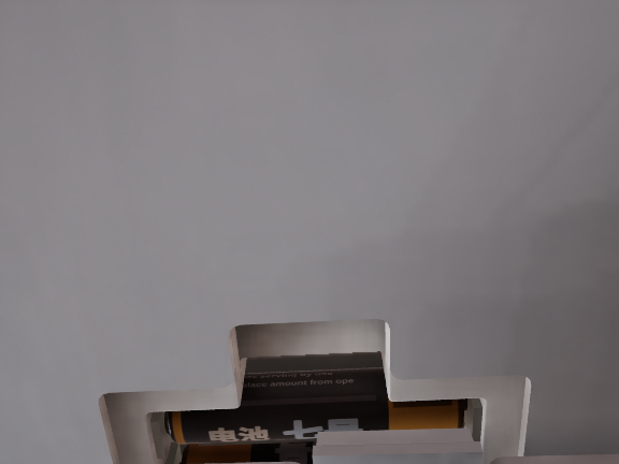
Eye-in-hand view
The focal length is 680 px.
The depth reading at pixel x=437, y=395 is 96 mm.
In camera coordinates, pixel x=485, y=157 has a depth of 78 mm.
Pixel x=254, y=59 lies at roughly 73 mm from the camera.
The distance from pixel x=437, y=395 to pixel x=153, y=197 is 48 mm.
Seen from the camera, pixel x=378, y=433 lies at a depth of 81 mm.
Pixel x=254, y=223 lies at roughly 82 mm from the camera.
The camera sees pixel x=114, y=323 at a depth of 88 mm.
